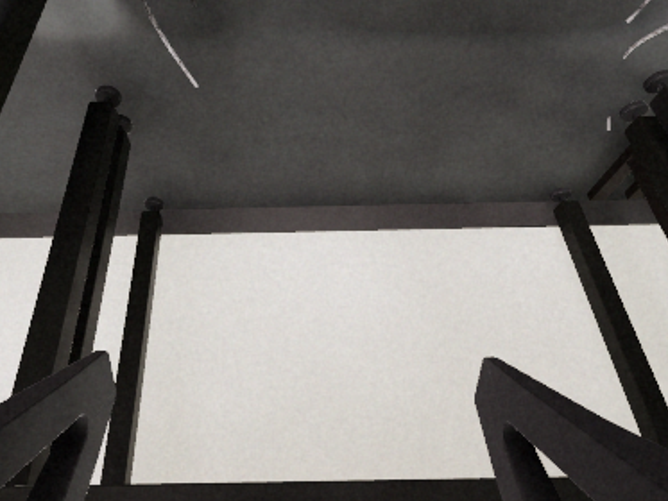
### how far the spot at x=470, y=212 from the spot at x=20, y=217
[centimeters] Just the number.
127.1

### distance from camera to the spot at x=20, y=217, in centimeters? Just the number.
120.0

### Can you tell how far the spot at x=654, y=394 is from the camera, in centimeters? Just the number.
106.0

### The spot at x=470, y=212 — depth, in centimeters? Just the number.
133.2

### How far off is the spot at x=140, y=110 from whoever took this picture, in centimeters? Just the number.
92.3

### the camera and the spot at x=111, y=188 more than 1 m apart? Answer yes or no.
no

